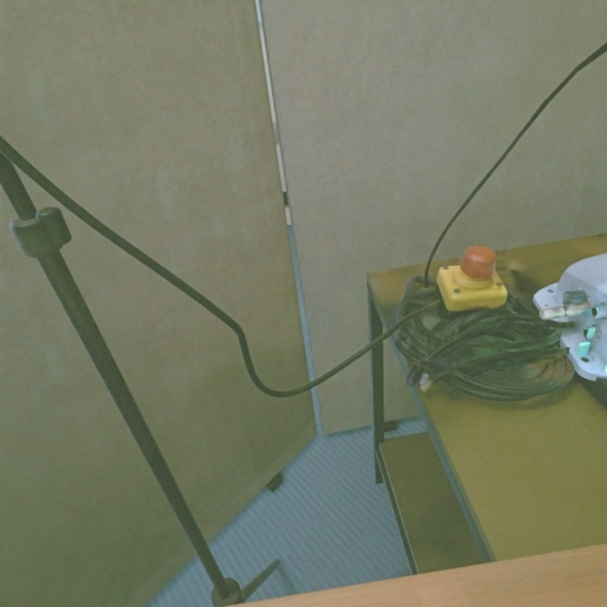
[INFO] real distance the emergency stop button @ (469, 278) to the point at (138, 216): 453 millimetres
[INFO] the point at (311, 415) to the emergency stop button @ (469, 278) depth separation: 540 millimetres
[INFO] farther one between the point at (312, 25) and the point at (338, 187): The point at (338, 187)
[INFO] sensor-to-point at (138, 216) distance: 601 millimetres
